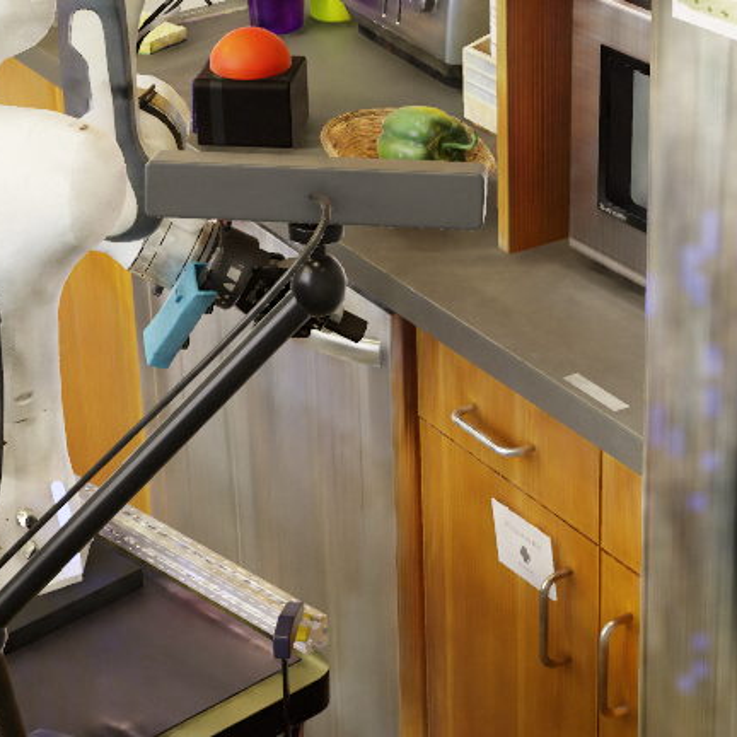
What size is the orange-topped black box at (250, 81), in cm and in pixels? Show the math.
Actual size: about 12.7 cm
Endpoints: (248, 146), (253, 27)
Apparent size = sqrt((253 - 248)^2 + (146 - 27)^2) = 119 px
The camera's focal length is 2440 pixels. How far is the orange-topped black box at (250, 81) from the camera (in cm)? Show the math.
Distance from the camera = focal length * actual size / apparent size = 2440 * 12.7 / 119 = 260.4 cm
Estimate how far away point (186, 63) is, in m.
2.882
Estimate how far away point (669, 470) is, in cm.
166.2
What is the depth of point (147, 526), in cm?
202.7
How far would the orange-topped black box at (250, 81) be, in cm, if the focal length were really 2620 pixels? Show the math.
Distance from the camera = focal length * actual size / apparent size = 2620 * 12.7 / 119 = 279.6 cm
